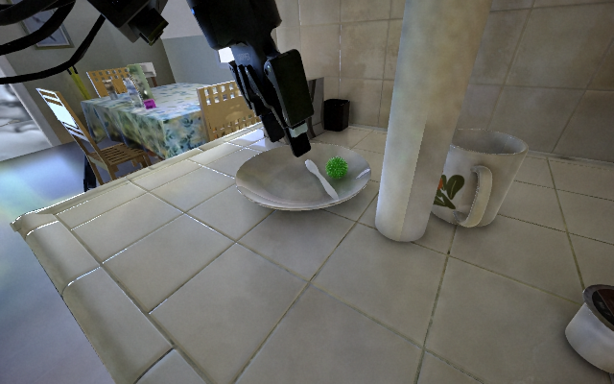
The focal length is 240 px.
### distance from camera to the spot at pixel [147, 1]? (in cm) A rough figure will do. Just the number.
14

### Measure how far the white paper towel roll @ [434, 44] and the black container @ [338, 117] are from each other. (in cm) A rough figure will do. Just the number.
42

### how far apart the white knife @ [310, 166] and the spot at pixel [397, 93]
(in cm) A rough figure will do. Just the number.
23

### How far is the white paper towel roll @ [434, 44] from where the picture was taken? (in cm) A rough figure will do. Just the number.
18

